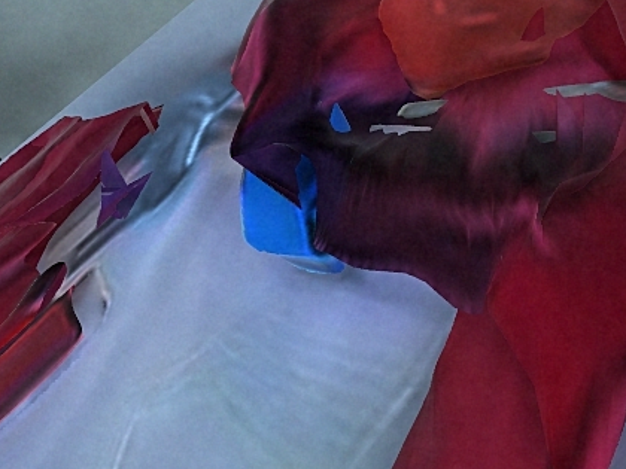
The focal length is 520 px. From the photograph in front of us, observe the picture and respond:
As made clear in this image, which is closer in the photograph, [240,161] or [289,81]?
[240,161]

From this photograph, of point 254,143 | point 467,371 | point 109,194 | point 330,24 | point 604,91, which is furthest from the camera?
point 109,194

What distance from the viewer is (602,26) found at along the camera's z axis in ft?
0.637

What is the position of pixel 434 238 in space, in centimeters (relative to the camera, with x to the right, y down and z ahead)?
(3.0, 0.1, 12.8)

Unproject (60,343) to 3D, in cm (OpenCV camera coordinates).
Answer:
(-12.2, 5.3, 24.5)

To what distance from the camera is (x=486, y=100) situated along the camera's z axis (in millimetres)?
194

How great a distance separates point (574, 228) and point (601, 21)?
0.132 meters

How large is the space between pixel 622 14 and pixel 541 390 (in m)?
0.085

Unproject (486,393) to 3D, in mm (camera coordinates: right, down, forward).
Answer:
(35, 33, 106)

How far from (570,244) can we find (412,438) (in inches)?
2.11

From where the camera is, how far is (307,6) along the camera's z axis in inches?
8.51

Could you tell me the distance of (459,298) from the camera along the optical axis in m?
0.110

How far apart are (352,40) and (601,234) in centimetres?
14.2

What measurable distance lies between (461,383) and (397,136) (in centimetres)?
11.5

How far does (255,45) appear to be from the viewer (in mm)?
194

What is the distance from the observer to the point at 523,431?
91mm

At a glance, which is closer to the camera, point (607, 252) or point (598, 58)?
point (607, 252)

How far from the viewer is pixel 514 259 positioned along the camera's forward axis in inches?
4.61

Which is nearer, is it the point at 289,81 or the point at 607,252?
the point at 607,252

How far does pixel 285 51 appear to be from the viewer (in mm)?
190

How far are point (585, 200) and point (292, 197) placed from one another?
9.1 cm

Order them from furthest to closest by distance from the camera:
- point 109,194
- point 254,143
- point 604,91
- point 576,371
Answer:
point 109,194 → point 604,91 → point 254,143 → point 576,371

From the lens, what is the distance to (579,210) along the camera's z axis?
0.107 m
